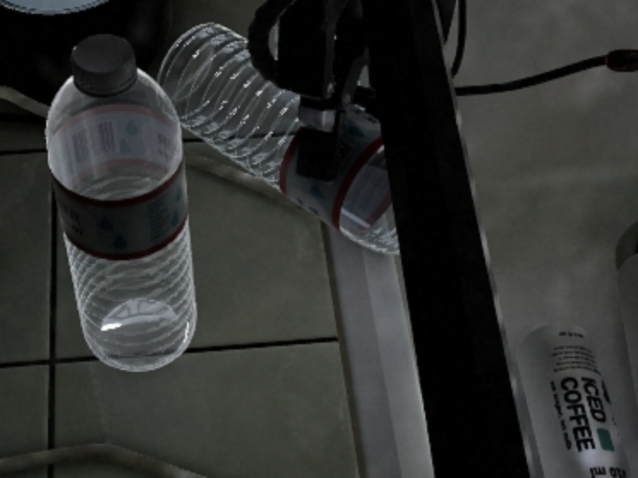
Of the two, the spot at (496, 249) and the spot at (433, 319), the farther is the spot at (496, 249).
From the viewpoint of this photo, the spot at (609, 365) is 1.015 meters away.
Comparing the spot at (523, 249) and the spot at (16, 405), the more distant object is the spot at (523, 249).
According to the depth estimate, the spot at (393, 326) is 0.716 meters from the camera.
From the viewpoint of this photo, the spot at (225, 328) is 0.709 meters away.
